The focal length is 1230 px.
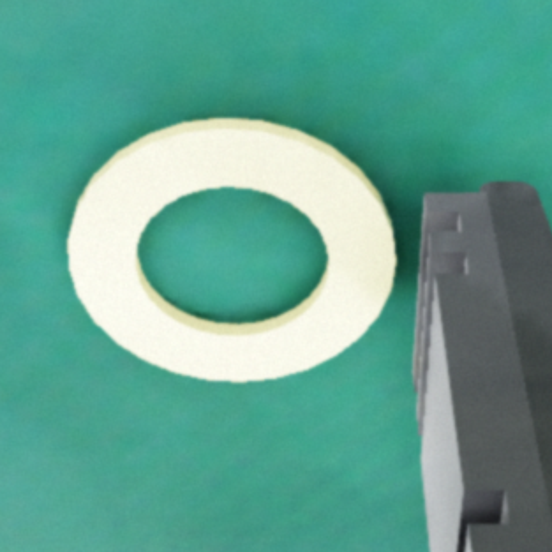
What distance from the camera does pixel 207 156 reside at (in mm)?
83

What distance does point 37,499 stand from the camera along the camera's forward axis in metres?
0.109

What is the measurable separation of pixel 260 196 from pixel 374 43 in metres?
0.015

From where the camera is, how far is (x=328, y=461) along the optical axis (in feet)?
0.346

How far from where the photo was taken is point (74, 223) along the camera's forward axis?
0.286 ft

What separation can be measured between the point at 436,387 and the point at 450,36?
0.075 ft

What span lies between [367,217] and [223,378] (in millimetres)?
19

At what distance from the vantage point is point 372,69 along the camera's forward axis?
3.17 inches

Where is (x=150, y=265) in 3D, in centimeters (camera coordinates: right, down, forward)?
(-0.9, -0.1, 9.2)

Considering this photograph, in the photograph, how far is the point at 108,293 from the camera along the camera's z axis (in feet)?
0.299

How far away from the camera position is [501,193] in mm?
79

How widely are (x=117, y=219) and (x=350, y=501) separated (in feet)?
0.120

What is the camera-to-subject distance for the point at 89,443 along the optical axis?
0.343ft

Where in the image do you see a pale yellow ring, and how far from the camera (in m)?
(335, 318), 0.092 m

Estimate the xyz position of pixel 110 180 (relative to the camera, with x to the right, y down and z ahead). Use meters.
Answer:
(-0.011, -0.007, 0.085)
